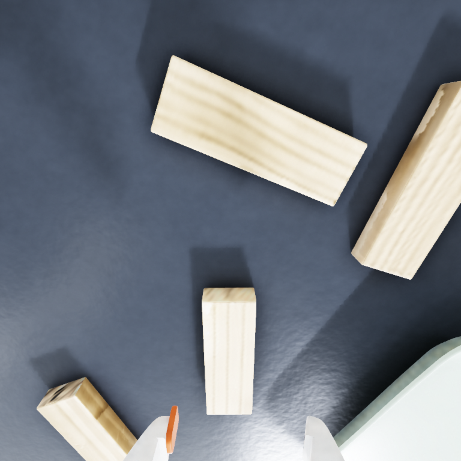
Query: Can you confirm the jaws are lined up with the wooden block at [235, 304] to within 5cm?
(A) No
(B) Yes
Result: B
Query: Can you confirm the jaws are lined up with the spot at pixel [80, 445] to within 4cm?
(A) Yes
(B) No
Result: B
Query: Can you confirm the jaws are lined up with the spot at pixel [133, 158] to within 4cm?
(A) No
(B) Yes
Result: A
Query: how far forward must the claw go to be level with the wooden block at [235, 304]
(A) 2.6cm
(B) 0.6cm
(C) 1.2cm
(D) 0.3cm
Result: A
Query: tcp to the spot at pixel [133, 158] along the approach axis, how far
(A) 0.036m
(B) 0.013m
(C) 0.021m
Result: A
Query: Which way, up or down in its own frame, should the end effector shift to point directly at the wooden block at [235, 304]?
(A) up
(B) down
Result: A
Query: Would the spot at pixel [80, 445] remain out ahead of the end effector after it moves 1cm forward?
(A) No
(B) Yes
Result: B
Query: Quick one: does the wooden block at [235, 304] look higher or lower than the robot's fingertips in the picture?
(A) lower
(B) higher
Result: B
